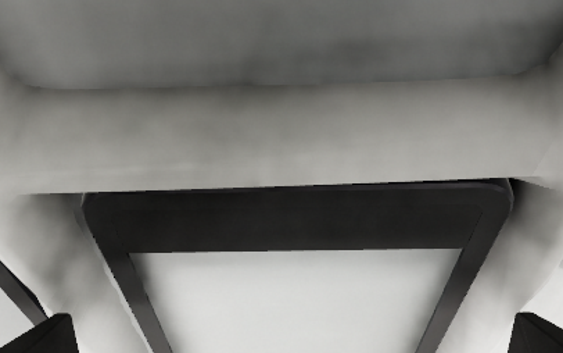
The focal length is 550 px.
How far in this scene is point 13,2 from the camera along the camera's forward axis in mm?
71

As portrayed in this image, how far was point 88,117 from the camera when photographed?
0.267 feet

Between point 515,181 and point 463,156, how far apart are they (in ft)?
0.07

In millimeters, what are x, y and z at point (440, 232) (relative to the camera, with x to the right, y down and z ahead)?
(29, 10, 102)

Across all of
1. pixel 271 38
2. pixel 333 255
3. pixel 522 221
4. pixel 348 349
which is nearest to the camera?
pixel 271 38

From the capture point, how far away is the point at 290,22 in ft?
0.24

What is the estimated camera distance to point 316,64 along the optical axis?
0.08 metres

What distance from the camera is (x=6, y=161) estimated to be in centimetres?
7.9

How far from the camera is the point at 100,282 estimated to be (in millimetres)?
126

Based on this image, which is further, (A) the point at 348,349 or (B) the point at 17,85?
(A) the point at 348,349

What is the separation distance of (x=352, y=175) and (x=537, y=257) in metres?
0.04

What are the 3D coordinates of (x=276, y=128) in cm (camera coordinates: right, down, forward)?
(-0.1, -0.7, 8.0)

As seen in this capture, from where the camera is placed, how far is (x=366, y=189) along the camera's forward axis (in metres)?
0.09

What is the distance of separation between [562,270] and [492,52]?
0.237 ft

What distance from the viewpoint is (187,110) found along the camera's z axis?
0.08 meters

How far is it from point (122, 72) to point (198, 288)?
6.9cm

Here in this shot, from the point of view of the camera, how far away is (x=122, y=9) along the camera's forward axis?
0.07m

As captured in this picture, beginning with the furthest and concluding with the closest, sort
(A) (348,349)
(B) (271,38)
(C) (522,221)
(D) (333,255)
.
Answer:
1. (A) (348,349)
2. (D) (333,255)
3. (C) (522,221)
4. (B) (271,38)

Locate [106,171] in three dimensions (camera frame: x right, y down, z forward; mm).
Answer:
(-25, -1, 79)

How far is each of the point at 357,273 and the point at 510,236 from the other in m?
0.04

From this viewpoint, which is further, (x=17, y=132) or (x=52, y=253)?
(x=52, y=253)

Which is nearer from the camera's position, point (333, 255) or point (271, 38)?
point (271, 38)
